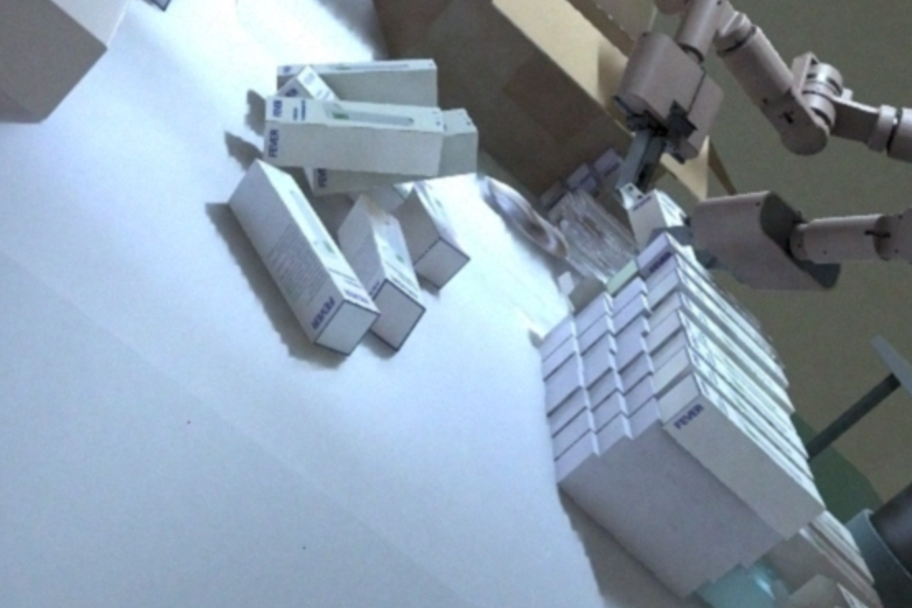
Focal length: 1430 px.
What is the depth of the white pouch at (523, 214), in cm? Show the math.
Physical size ≈ 14.8 cm
Endpoints: (485, 178), (566, 256)
Size in the image = √((566 − 485)² + (256 − 178)²) = 112 px
Distance from the camera = focal length × physical size ÷ size in the image = 1430 × 14.8 ÷ 112 = 189.0 cm
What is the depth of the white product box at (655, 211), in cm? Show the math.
Physical size ≈ 5.6 cm
Endpoints: (630, 220), (674, 205)
Size in the image = √((674 − 630)² + (220 − 205)²) = 46 px
Distance from the camera = focal length × physical size ÷ size in the image = 1430 × 5.6 ÷ 46 = 174.1 cm
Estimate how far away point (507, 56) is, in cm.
203.4
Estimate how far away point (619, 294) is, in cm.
147.7
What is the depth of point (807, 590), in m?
1.279
